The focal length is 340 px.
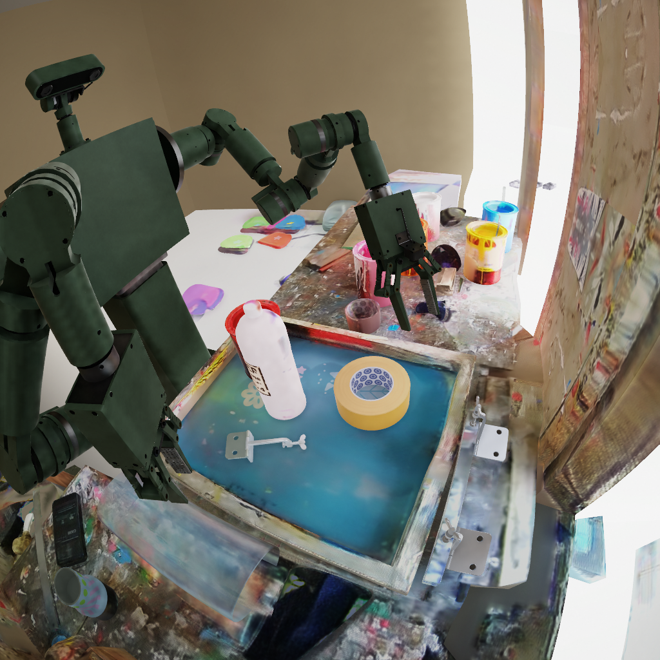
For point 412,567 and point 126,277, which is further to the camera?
point 126,277

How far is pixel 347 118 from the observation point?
455 millimetres

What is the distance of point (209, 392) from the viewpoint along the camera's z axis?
0.711 m

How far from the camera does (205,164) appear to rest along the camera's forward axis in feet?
2.776

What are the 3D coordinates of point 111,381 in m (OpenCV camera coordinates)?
(-0.169, 0.040, 0.226)

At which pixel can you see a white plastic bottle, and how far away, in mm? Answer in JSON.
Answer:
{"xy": [269, 370], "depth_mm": 539}

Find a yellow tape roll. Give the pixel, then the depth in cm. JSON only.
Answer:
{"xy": [397, 383], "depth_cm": 60.0}

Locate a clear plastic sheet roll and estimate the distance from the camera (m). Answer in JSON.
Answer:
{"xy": [212, 552], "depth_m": 0.383}

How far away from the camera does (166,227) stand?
65.7cm

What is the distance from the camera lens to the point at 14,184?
37.7 centimetres

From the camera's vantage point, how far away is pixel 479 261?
828mm

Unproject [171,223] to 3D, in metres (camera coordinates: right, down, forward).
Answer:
(-0.344, -0.231, 0.668)

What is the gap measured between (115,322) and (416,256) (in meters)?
0.672

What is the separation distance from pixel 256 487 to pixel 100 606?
35.7cm

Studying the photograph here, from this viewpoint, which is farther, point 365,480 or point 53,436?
point 365,480

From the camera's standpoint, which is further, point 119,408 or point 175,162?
point 175,162

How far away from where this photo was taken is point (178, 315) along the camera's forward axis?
755mm

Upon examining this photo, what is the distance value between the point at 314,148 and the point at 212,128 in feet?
1.548

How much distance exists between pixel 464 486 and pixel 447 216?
0.991m

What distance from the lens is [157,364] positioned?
0.741 m

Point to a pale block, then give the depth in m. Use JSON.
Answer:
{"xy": [446, 283], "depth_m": 0.849}

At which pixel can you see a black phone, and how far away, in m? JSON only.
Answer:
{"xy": [62, 523], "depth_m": 0.468}
